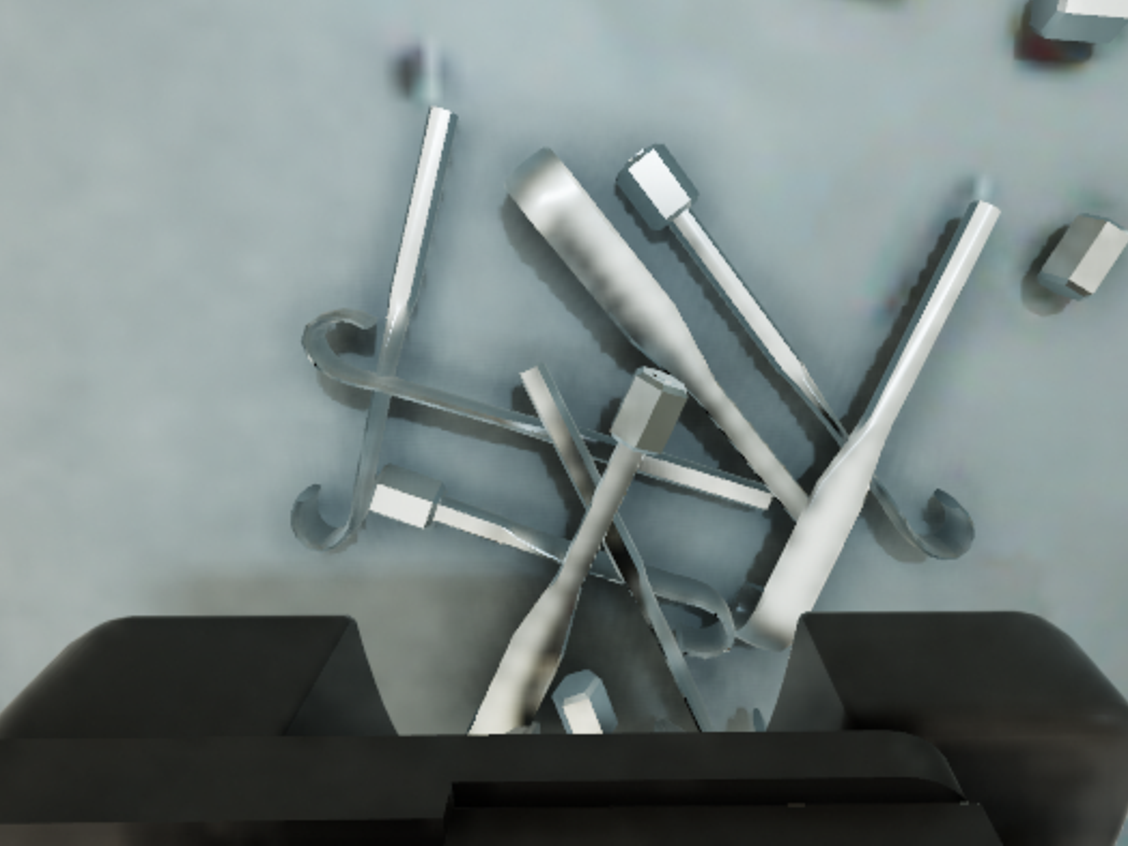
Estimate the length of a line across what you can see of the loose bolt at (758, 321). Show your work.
True span ≈ 6.7 cm
Opposite edges: (635, 156), (847, 440)
Span in pixels = √((847 − 635)² + (440 − 156)²) = 354 px
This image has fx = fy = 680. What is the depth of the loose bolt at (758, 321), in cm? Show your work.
Depth = focal length × true span / span in pixels = 680 × 6.7 / 354 = 12.9 cm
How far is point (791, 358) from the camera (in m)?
0.13
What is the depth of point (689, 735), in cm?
4.0
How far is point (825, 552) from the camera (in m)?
0.13
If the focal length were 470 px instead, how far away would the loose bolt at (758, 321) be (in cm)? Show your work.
Depth = focal length × true span / span in pixels = 470 × 6.7 / 354 = 8.9 cm
